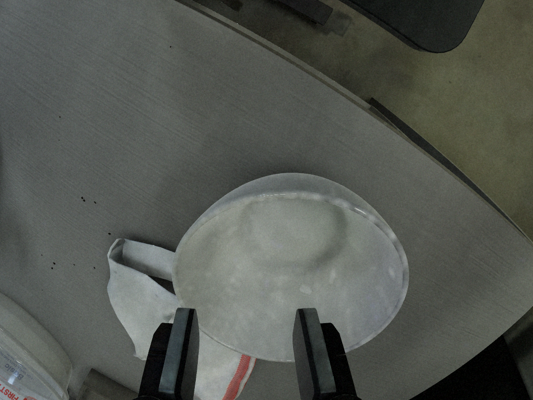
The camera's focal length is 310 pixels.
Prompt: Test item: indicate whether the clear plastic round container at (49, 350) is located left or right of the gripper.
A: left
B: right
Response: A

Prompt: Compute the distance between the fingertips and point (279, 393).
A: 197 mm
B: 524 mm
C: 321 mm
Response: C

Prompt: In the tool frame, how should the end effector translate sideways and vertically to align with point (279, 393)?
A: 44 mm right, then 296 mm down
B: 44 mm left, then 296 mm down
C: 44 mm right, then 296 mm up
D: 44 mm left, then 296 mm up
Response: A

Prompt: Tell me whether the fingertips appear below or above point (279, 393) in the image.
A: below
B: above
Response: B

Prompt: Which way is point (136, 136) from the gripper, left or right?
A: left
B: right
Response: A

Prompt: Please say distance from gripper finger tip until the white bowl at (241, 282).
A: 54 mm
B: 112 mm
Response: B

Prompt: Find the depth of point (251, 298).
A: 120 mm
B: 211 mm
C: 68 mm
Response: B

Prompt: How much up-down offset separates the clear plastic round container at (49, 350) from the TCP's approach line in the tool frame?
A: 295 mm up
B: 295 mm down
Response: B

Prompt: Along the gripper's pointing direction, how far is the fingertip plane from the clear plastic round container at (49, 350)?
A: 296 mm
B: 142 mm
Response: B

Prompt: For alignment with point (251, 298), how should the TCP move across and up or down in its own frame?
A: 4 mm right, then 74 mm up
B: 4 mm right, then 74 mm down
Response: B

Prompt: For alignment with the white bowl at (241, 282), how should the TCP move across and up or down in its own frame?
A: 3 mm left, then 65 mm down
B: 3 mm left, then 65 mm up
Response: A

